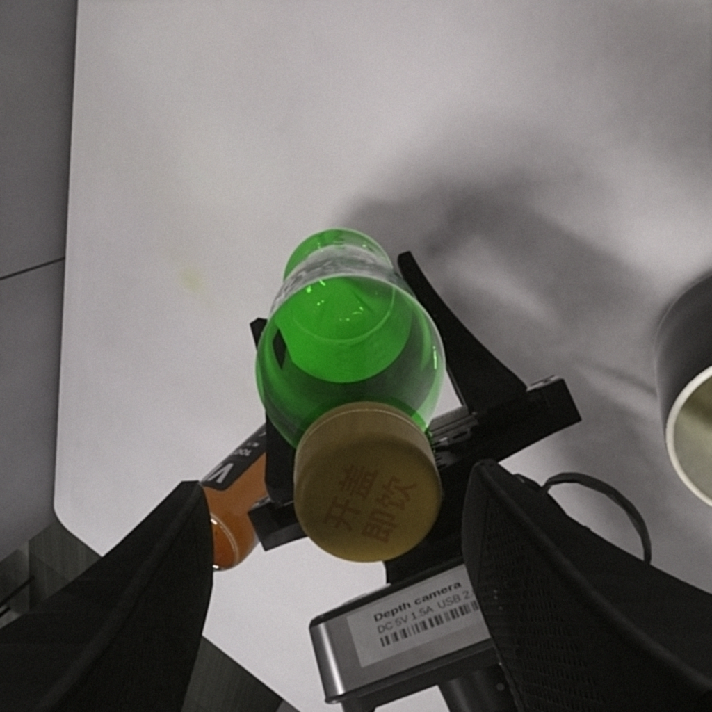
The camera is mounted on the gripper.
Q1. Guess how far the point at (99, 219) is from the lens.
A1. 45.8 centimetres

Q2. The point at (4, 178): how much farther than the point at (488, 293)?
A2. 7.1 centimetres

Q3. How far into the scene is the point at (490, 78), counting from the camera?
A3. 28.9 centimetres

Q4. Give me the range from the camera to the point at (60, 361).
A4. 57.6 centimetres

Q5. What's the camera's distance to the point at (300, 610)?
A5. 56.7 centimetres

